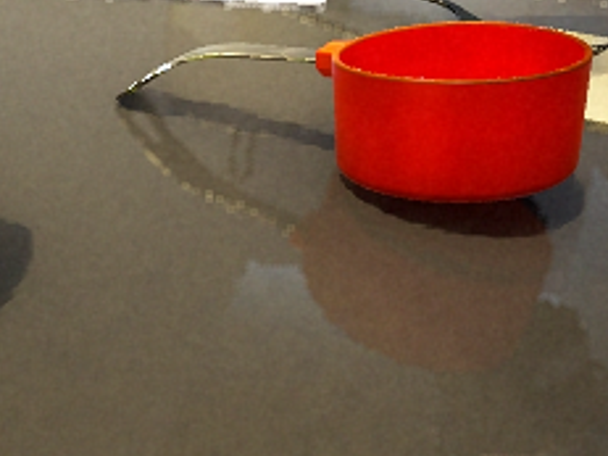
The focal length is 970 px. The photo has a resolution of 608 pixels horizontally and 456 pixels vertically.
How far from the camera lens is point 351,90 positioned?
0.260 metres

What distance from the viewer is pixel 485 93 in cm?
24.1

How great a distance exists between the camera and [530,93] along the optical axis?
244 millimetres

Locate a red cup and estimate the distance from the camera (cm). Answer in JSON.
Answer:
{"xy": [448, 143], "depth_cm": 24.8}

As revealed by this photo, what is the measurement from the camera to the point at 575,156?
0.875 feet

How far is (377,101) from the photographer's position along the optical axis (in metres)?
0.253

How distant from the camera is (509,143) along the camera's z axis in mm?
249

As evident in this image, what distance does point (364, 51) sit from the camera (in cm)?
29.7
